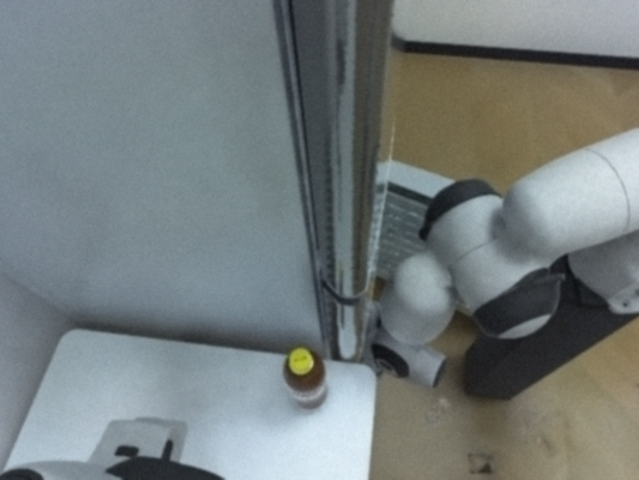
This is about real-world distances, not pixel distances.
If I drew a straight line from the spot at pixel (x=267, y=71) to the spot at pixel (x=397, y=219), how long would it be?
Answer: ~988 mm
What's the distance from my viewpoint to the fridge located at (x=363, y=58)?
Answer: ~270 mm
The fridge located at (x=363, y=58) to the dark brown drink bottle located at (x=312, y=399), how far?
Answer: ~601 mm
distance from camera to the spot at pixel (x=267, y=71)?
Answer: ~317 mm
